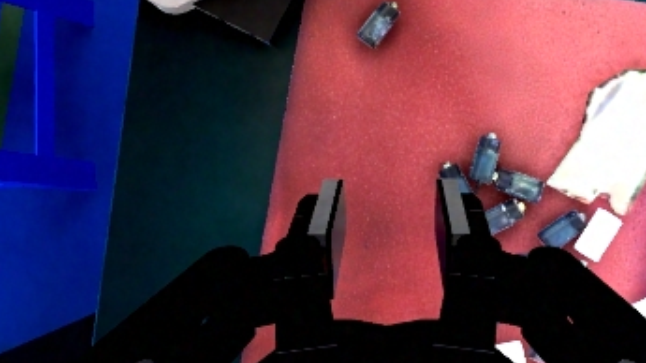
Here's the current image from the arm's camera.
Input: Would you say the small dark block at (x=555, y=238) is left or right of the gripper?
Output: right
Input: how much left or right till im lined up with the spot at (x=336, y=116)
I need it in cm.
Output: About 3.1 centimeters to the left, I think.
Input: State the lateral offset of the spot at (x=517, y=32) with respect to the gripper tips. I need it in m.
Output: I'd say 0.068 meters to the right.
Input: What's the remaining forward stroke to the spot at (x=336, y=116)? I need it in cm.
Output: About 13.3 centimeters.
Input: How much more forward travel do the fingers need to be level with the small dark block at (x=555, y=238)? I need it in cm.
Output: Roughly 9.2 centimeters.
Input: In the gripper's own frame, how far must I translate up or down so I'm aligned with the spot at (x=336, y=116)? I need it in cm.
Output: Go 1.7 centimeters down.
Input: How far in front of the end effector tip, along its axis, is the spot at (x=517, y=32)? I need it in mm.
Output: About 151 millimeters.
